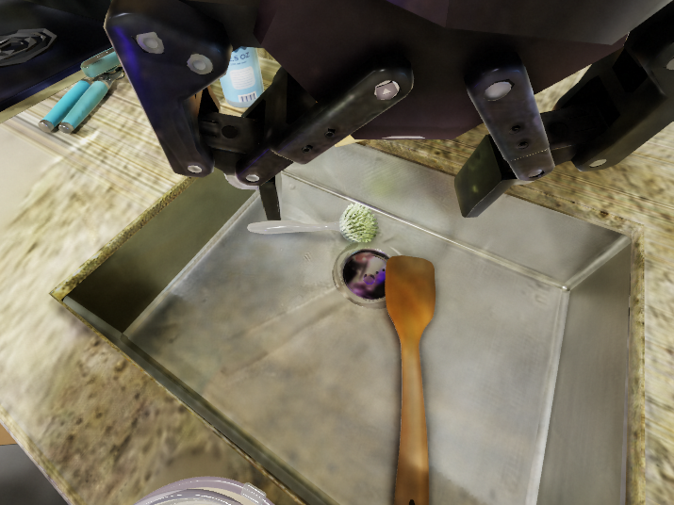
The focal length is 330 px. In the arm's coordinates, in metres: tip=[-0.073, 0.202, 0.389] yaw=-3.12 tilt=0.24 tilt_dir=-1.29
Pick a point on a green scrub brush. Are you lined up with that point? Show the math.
Green scrub brush: at (348, 220)
Where the gripper would land: (345, 371)
Gap right in the picture ≈ 0.023 m
Gap up in the picture ≈ 0.220 m
Picture right, in the arm's axes = (cos(yaw), sin(yaw)) = (cos(-3.12), sin(-3.12)) = (-1.000, -0.022)
Picture up, in the arm's axes = (-sin(yaw), cos(yaw)) = (0.022, -1.000)
Move = gap right × picture right + gap up × picture up = 0.023 × (-1.000, -0.022) + 0.220 × (0.022, -1.000) = (-0.018, -0.221) m
Target = tip + move = (-0.073, 0.202) + (-0.018, -0.221) = (-0.091, -0.019) m
Length of the move = √((-0.018)² + (-0.221)²) = 0.222 m
Lined up (within 0.02 m)? 0.222 ≥ 0.02, so no
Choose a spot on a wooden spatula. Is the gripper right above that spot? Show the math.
Wooden spatula: at (419, 299)
Where the gripper would land: (345, 371)
Gap right in the picture ≈ 0.115 m
Gap up in the picture ≈ 0.092 m
Picture right, in the arm's axes = (cos(yaw), sin(yaw)) = (cos(-3.12), sin(-3.12)) = (-1.000, -0.022)
Picture up, in the arm's axes = (-sin(yaw), cos(yaw)) = (0.022, -1.000)
Move = gap right × picture right + gap up × picture up = 0.115 × (-1.000, -0.022) + 0.092 × (0.022, -1.000) = (-0.113, -0.095) m
Target = tip + move = (-0.073, 0.202) + (-0.113, -0.095) = (-0.186, 0.107) m
Length of the move = √((-0.113)² + (-0.095)²) = 0.148 m
Lined up (within 0.02 m)? 0.148 ≥ 0.02, so no
